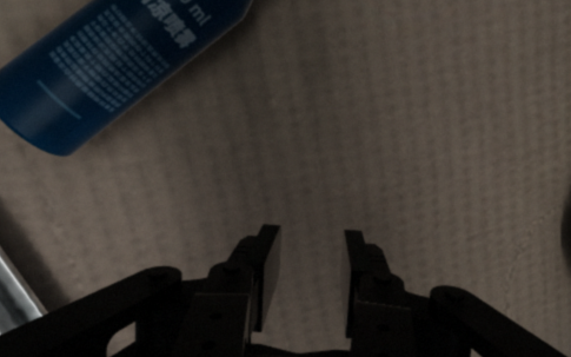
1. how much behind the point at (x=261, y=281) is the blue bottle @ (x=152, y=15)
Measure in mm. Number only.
31
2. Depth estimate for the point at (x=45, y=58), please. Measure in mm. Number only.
154
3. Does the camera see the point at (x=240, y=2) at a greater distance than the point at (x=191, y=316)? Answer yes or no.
yes
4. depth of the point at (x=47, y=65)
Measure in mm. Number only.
153
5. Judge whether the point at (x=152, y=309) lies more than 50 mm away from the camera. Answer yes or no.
yes
